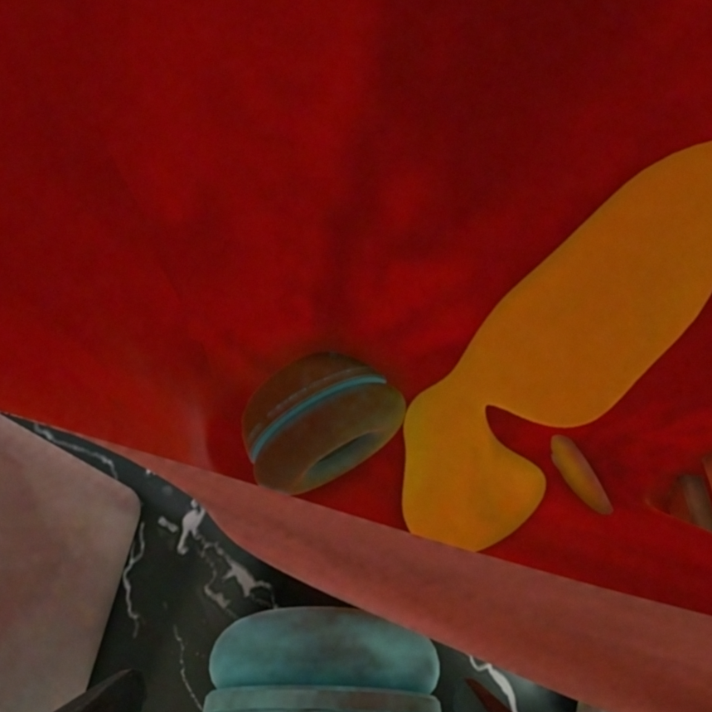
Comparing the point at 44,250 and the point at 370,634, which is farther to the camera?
the point at 370,634

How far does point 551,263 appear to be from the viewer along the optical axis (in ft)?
0.33

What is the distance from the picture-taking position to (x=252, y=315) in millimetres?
139

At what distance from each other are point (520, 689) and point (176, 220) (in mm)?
223

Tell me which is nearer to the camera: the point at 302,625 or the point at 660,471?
the point at 302,625

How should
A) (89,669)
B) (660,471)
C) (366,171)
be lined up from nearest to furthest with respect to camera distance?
(366,171), (89,669), (660,471)

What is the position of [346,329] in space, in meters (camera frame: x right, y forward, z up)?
(-0.004, 0.143, 0.010)

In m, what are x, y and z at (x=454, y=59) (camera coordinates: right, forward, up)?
(0.018, 0.070, 0.055)

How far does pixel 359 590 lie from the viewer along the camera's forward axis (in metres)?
0.07

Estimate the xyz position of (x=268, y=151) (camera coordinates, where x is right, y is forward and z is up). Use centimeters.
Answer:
(-2.2, 8.9, 5.0)

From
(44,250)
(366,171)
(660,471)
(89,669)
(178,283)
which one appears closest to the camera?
(44,250)

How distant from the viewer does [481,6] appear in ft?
0.21

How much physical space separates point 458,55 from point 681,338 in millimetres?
110

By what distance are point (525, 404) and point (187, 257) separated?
123 mm

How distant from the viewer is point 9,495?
10.7 centimetres

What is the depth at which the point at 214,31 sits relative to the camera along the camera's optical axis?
7.1 cm

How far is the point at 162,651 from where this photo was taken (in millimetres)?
149

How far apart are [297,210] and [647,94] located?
0.08m

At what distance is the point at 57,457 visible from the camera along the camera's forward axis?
129 mm

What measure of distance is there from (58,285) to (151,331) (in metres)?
0.05

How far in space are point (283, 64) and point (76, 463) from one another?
0.16 meters

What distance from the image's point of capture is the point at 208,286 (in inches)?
4.80

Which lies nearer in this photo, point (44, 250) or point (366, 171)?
point (44, 250)
